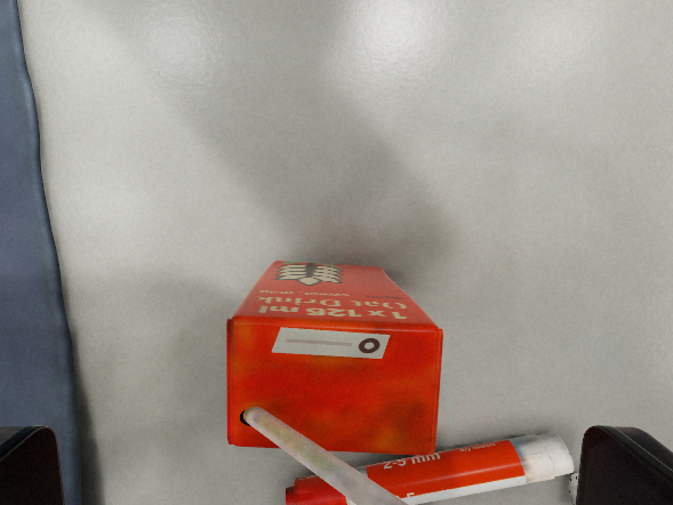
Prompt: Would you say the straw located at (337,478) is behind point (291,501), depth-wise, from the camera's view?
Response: Nope.

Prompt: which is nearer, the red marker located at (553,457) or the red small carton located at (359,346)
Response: That's the red small carton.

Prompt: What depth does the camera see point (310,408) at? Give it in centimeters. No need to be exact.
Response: The camera is 10 centimeters from point (310,408).

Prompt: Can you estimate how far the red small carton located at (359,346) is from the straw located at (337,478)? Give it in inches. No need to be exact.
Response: Looks like 1 inch.

